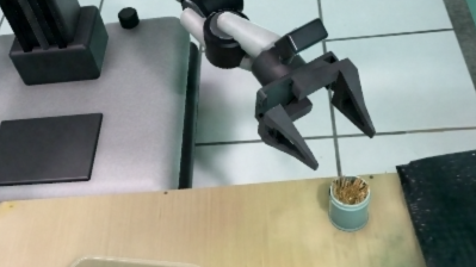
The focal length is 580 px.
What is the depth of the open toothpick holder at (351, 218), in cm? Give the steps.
Actual span ≈ 4.5 cm
Edge pixels: (329, 205), (368, 209)
Span in pixels = sqrt((368 - 329)^2 + (209 - 205)^2) = 39 px
Distance from the camera = focal length * actual span / span in pixels = 580 * 4.5 / 39 = 66.9 cm
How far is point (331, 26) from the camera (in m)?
1.367
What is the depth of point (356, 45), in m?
1.312
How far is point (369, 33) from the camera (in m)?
1.329
